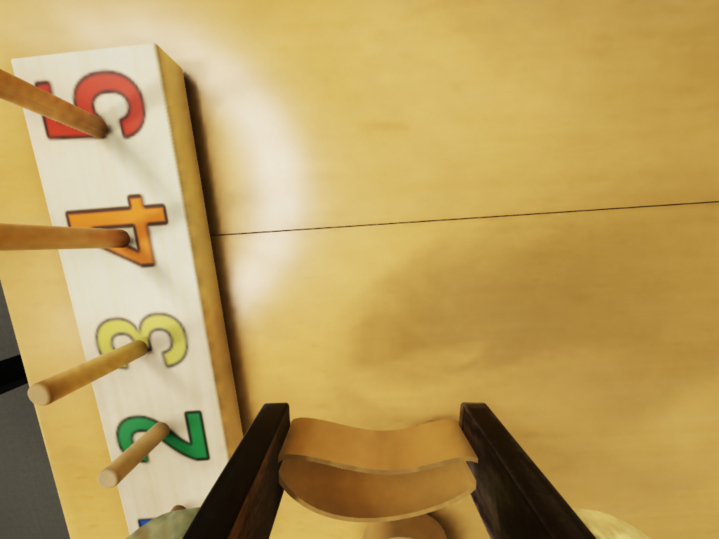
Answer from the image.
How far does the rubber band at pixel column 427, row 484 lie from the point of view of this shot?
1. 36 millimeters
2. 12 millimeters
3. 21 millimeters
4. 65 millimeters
4
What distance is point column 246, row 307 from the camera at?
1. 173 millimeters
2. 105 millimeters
2
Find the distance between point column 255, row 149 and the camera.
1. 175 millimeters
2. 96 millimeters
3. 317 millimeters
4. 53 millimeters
2
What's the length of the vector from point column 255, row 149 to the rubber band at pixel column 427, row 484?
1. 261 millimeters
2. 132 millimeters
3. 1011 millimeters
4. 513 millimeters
2
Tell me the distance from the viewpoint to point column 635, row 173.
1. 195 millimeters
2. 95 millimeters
2
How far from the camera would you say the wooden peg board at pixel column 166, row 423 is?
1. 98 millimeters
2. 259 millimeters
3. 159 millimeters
1
